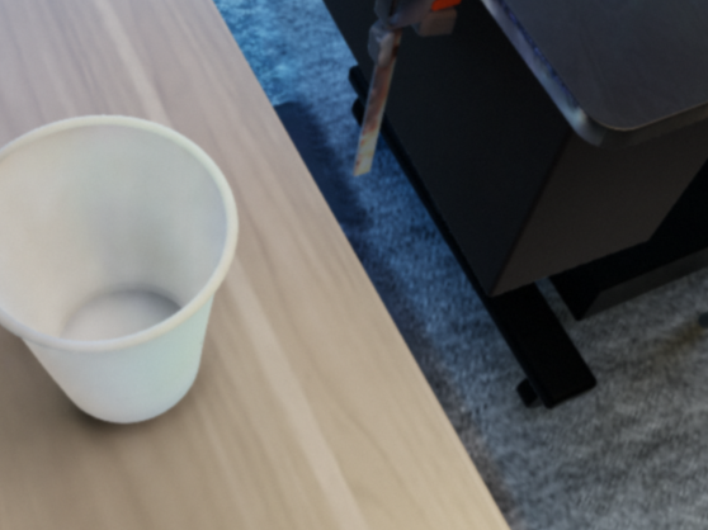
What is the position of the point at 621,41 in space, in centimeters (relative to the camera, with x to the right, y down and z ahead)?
(14.3, -12.0, 51.4)

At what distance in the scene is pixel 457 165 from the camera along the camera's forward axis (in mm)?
709

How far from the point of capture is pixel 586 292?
112.5 centimetres

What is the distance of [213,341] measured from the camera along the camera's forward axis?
16.12 inches

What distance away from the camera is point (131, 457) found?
1.250 ft

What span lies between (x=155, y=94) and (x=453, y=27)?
0.252 m

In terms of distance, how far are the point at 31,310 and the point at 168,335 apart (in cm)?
8.4

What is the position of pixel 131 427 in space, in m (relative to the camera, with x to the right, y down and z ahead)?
(-0.090, 0.066, 0.387)

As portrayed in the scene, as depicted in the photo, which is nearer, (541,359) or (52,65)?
(52,65)

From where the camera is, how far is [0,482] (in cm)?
37.1

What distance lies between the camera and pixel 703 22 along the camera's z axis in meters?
0.528

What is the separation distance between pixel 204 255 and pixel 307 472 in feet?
0.323

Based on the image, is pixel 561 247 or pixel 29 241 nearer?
pixel 29 241

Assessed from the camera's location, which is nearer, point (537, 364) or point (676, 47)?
point (676, 47)

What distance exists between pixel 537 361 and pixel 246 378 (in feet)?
2.576

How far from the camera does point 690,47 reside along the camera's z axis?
0.517 meters

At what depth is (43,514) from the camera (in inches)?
14.43

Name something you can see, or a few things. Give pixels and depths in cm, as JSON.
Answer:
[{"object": "white cup", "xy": [133, 212], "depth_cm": 37.0}]
